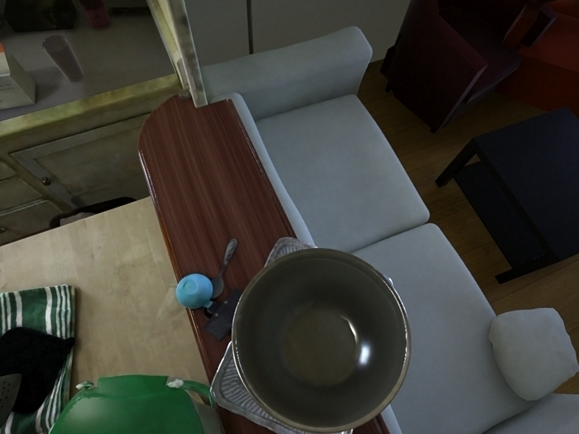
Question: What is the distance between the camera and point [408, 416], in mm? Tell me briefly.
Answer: Depth: 1235 mm.

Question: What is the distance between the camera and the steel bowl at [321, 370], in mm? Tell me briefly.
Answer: Depth: 610 mm.

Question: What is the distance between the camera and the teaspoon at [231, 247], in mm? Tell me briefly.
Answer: Depth: 792 mm.

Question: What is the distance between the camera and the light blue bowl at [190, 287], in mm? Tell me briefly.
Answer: Depth: 720 mm.

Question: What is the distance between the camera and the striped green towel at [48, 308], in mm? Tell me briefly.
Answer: Depth: 853 mm.

